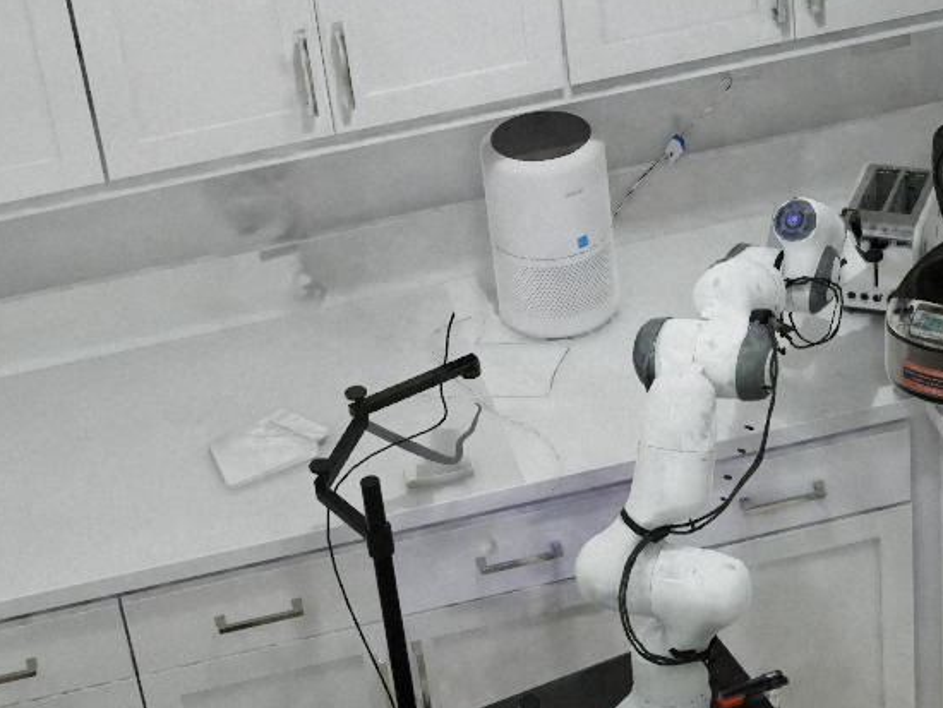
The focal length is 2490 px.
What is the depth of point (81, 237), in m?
4.479
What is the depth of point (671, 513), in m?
3.501
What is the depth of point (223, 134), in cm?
404.6
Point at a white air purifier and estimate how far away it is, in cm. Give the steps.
Pixel: (558, 158)
Edge pixels: (490, 231), (611, 216)
Span in pixels = sqrt((611 - 490)^2 + (231 - 216)^2) = 122 px
Real span: about 21.5 cm
Depth = focal length * real span / span in pixels = 2490 * 21.5 / 122 = 438.8 cm
